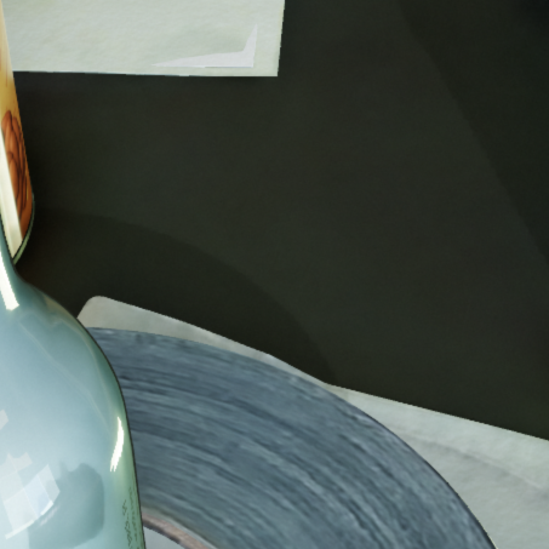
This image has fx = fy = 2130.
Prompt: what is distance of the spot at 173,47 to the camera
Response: 0.491 m

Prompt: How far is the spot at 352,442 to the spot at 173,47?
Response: 0.178 m

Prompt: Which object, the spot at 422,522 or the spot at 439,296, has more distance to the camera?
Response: the spot at 439,296

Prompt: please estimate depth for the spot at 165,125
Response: 0.475 m

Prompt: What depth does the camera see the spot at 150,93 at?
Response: 0.483 m

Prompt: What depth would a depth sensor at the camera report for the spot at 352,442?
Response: 0.336 m

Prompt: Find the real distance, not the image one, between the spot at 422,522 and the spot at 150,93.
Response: 0.185 m

